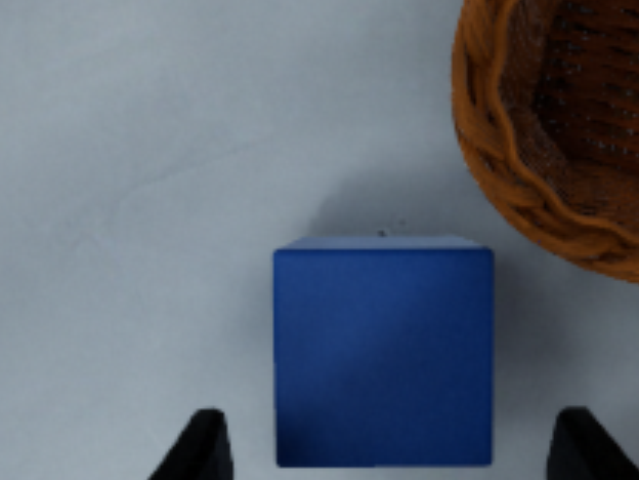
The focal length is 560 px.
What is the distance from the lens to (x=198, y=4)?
17.2 cm

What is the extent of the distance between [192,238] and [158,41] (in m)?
0.060

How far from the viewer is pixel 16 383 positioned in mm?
185

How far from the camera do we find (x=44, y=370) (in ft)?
0.602

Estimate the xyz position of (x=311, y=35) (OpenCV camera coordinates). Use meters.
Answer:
(-0.001, -0.061, 0.169)

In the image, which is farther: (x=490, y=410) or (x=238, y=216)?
(x=238, y=216)

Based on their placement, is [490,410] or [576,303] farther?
[576,303]

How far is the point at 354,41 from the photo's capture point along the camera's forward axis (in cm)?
16.8

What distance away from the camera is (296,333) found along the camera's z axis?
0.124m

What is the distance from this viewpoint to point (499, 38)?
0.103 m

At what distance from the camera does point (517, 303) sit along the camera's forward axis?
0.551 ft

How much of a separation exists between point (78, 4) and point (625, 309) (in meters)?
0.189

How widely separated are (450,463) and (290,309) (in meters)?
0.049

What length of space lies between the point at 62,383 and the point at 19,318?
2.4 centimetres

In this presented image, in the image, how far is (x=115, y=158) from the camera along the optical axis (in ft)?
0.582

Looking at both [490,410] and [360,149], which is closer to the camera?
[490,410]

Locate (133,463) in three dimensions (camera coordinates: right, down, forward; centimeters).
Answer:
(-5.6, 6.9, 18.3)

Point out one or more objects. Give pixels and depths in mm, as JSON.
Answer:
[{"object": "blue cube", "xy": [345, 324], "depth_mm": 123}]
